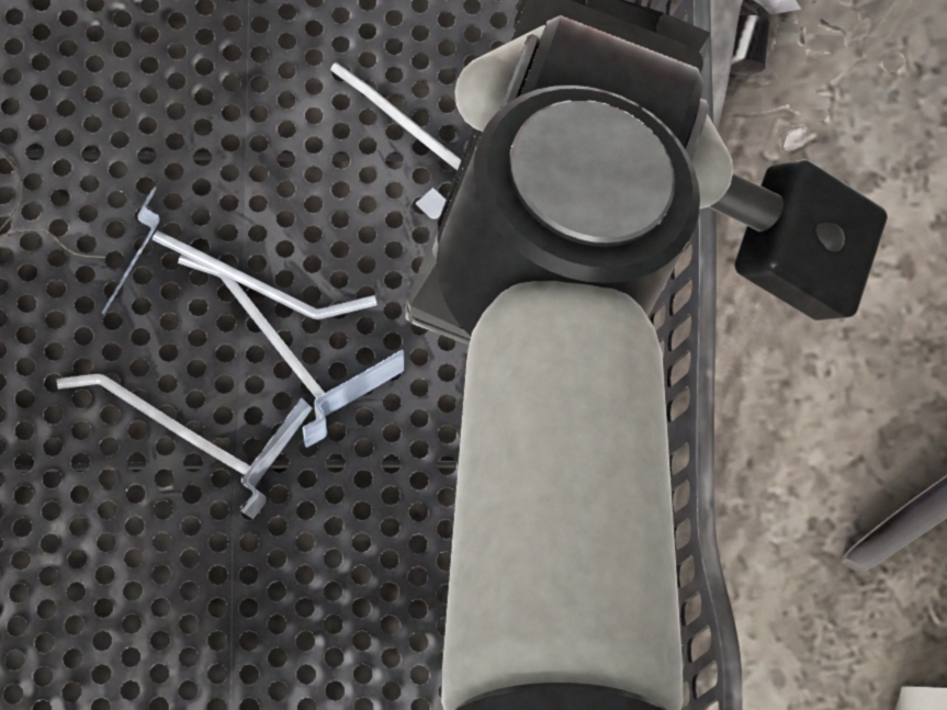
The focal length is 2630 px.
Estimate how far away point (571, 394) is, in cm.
68.3
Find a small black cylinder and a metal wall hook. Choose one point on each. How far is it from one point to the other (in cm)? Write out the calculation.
Small black cylinder: at (755, 32), depth: about 126.5 cm
Metal wall hook: at (224, 271), depth: about 121.1 cm
Gap in the image plane: about 27.5 cm
Depth gap = 126.5 - 121.1 = 5.4 cm
Distance = sqrt(gap in the image plane^2 + depth gap^2) = sqrt(27.5^2 + 5.4^2) = 28.0 cm
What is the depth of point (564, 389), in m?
0.683
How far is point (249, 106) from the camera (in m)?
1.243
